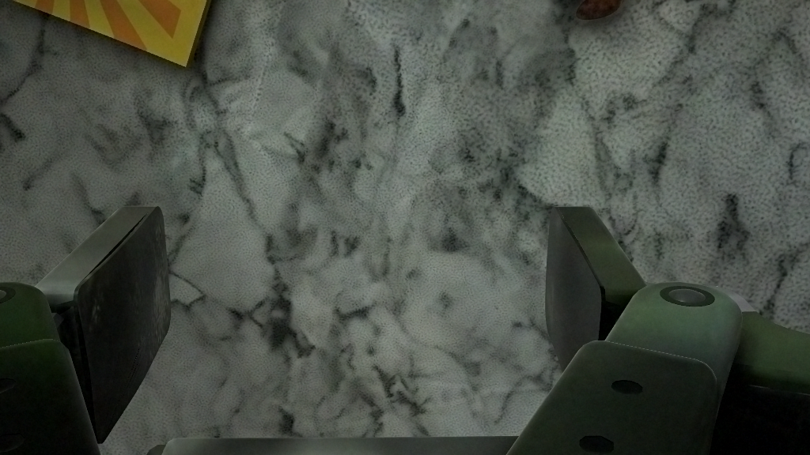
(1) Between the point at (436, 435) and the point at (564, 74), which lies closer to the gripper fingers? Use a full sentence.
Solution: Of the point at (436, 435) and the point at (564, 74), the fingers are closer to the point at (564, 74).
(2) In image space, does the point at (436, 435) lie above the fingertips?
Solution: No.
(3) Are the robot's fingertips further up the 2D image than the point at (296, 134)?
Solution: No.
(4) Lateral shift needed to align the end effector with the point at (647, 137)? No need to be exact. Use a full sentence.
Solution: With respect to the gripper tips, the lateral displacement of the point at (647, 137) is 5 inches to the right.
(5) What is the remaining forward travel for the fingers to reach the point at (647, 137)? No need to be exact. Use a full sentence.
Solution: The forward offset of the point at (647, 137) from the gripper's fingertips along the approach axis is 10 inches.
